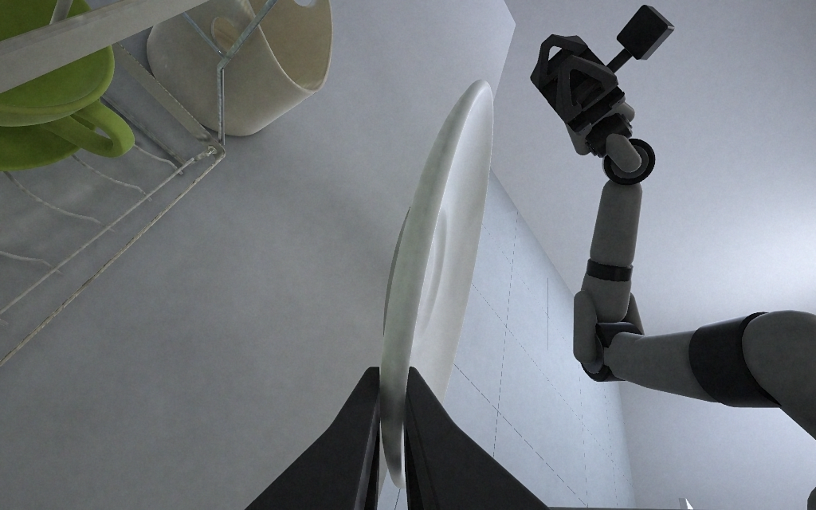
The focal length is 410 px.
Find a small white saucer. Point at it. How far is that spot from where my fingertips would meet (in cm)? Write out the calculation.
Where the fingertips would meet: at (391, 384), depth ~ 11.2 cm
Small white saucer: at (435, 310), depth ~ 18.0 cm
Forward = object depth - fingertip depth = 18.0 - 11.2 = 6.8 cm
Right of the fingertips ~ 1.7 cm
Down from the fingertips ~ -1.1 cm
Total distance = sqrt(forward**2 + right**2 + down**2) = sqrt(6.8**2 + 1.7**2 + (-1.1)**2) = 7.1 cm
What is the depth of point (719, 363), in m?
0.395
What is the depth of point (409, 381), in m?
0.097
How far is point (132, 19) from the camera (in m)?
0.093
